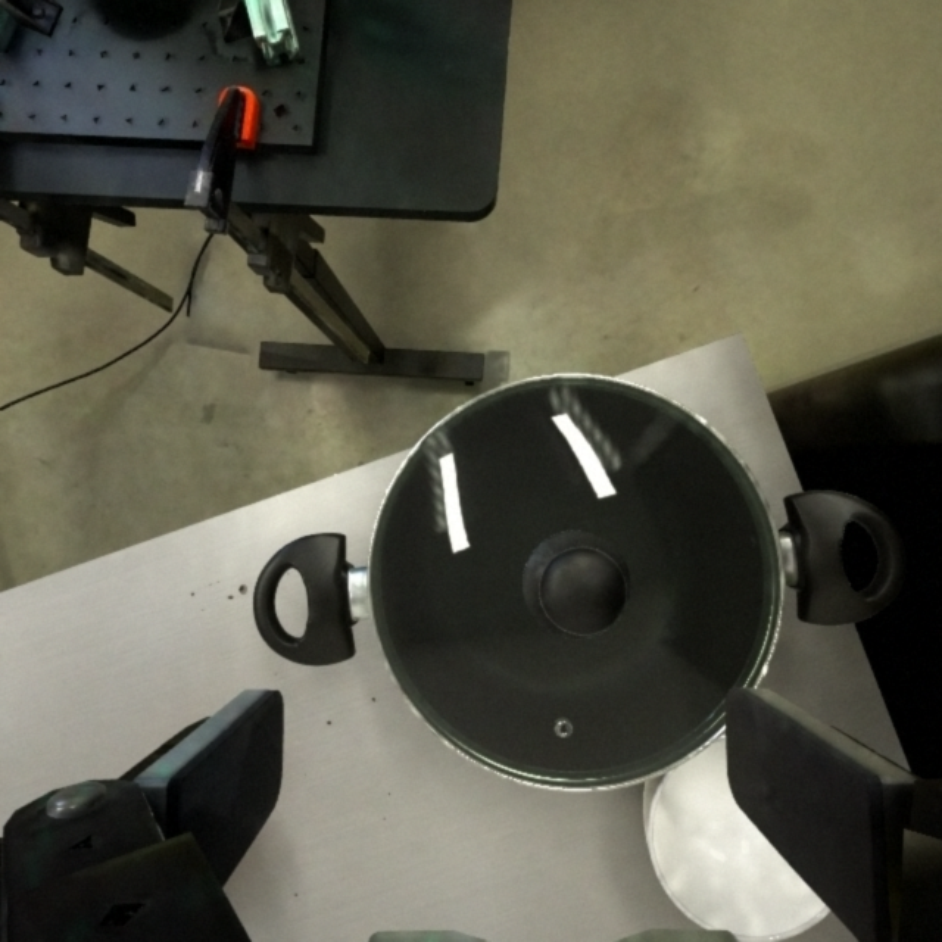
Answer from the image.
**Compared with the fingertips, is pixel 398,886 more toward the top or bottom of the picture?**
bottom

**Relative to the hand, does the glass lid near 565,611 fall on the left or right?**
right

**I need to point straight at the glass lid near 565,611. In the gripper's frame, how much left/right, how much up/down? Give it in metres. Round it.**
right by 0.04 metres; down by 0.01 metres

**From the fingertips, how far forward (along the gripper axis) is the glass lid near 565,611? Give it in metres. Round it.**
0.15 metres

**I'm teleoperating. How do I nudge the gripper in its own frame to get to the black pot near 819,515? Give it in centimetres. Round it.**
right by 20 centimetres; up by 4 centimetres; forward by 20 centimetres

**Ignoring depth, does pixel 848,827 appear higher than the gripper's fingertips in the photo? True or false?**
false

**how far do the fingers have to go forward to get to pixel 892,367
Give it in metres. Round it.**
0.27 metres

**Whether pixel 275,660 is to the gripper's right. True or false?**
false

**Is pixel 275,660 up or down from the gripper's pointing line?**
down

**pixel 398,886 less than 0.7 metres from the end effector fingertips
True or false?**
true

